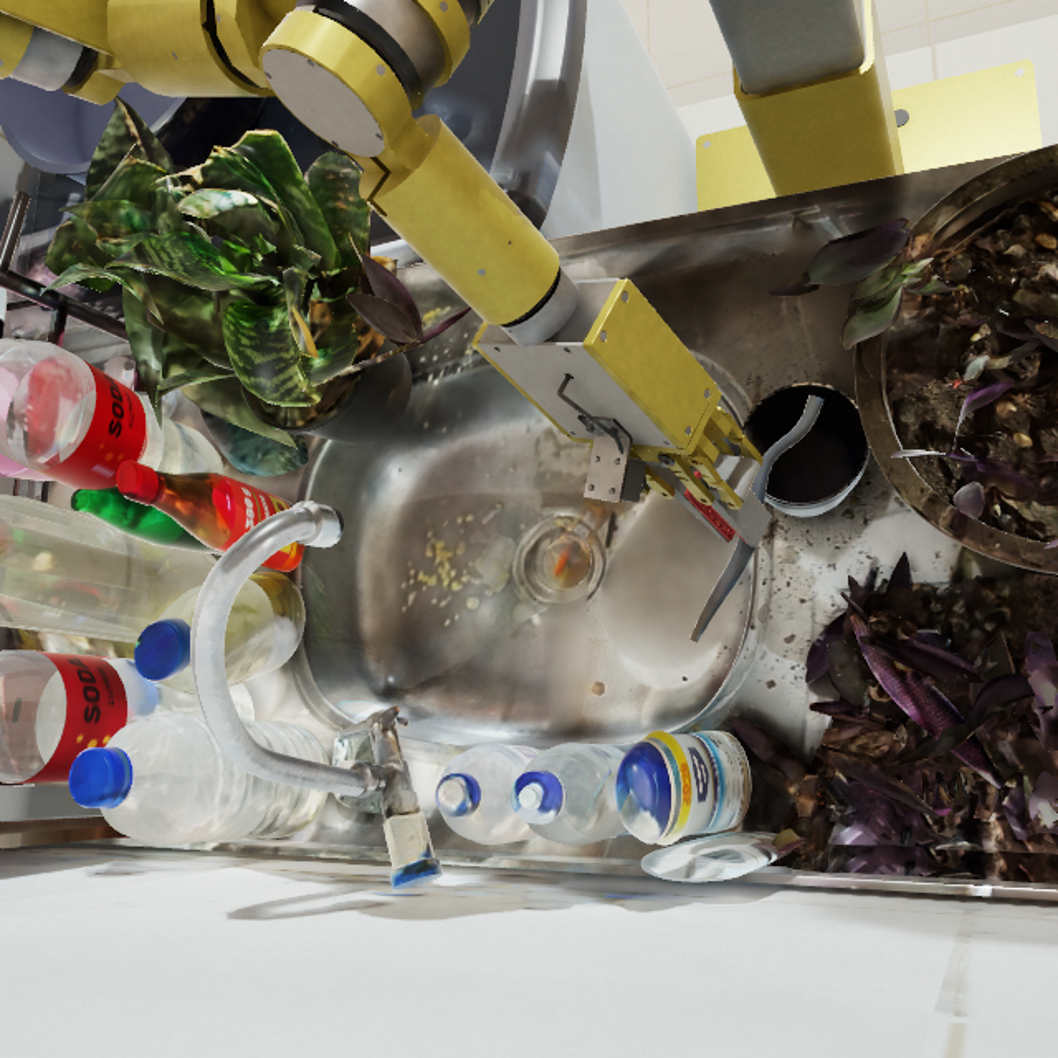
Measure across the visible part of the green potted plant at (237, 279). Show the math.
Physical size: about 26.2 cm
Edges: (208, 413), (271, 129)
Size in the image = sqrt((271 - 208)^2 + (413 - 129)^2) = 291 px
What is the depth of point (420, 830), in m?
0.68
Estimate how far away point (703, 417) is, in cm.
54.2
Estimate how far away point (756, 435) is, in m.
0.78
